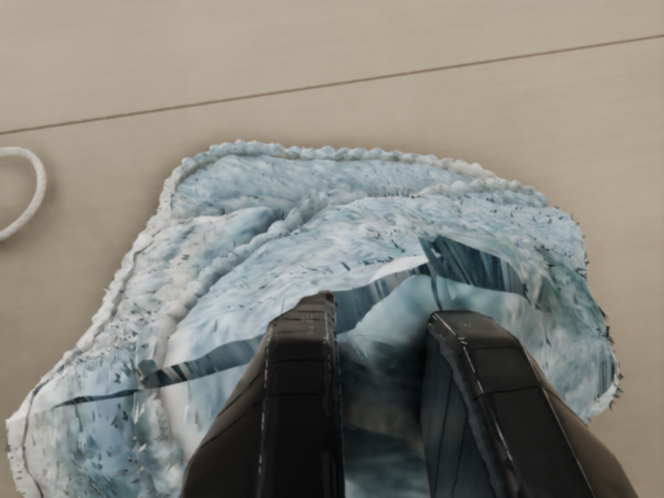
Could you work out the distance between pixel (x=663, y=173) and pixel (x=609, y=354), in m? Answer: About 0.163 meters.
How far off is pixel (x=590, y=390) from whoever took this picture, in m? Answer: About 0.134 meters.
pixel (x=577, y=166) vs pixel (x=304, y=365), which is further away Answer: Pixel (x=577, y=166).
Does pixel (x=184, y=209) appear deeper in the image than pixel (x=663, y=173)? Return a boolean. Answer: False
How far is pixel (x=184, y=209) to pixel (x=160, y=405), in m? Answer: About 0.109 meters.
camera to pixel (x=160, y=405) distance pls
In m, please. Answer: About 0.129 meters.
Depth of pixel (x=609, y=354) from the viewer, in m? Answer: About 0.134 meters.
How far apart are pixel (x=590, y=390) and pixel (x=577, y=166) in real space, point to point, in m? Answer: About 0.153 meters.
